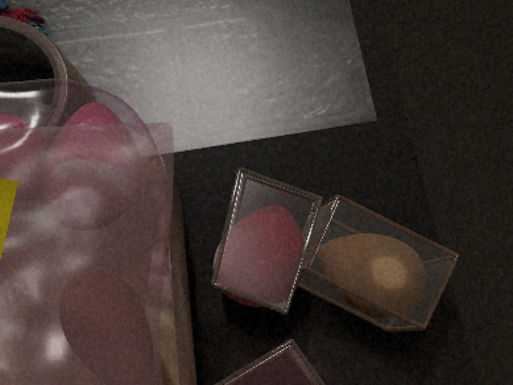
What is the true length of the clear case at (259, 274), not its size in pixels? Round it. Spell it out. Six centimetres.
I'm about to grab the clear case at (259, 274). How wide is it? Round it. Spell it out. Four centimetres.
